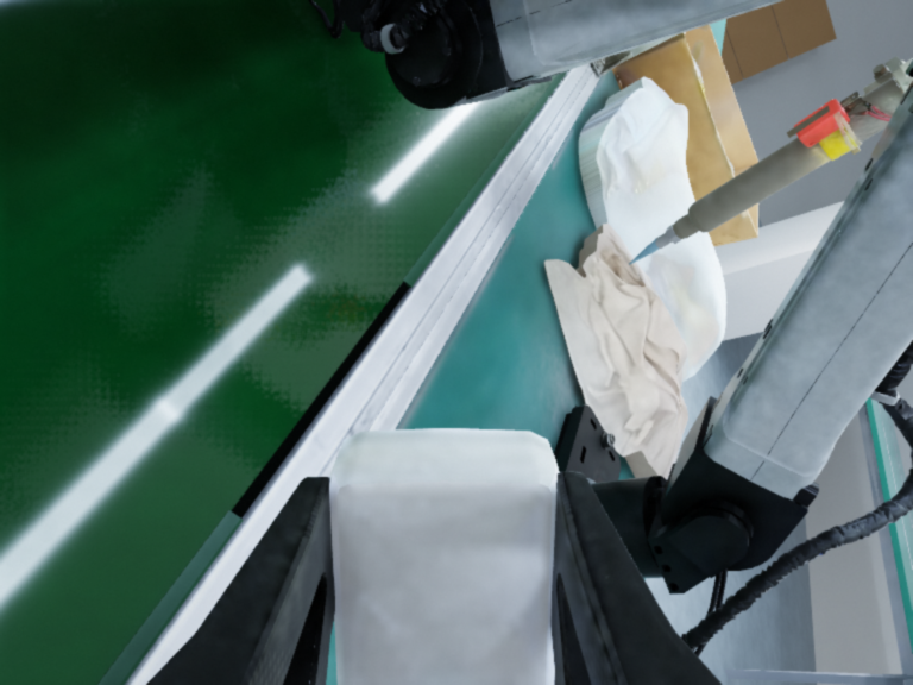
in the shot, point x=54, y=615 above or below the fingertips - Below
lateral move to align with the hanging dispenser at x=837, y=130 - Right by 24.8 cm
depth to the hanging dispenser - 42.1 cm
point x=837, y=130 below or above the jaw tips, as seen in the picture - Above
